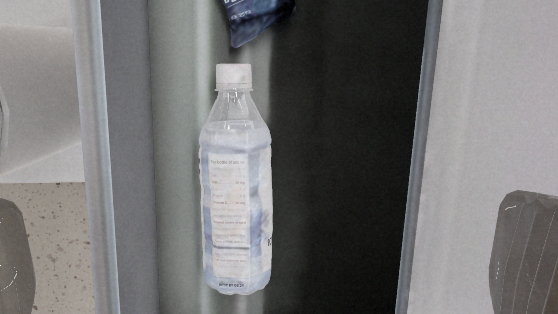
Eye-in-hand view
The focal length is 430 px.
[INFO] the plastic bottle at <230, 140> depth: 346 millimetres.
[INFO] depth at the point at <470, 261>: 193 millimetres.
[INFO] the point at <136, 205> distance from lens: 357 millimetres.
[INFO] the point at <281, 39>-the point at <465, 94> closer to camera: The point at <465, 94>.
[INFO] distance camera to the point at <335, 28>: 392 millimetres.
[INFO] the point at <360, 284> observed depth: 450 millimetres.
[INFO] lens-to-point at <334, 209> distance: 431 millimetres.
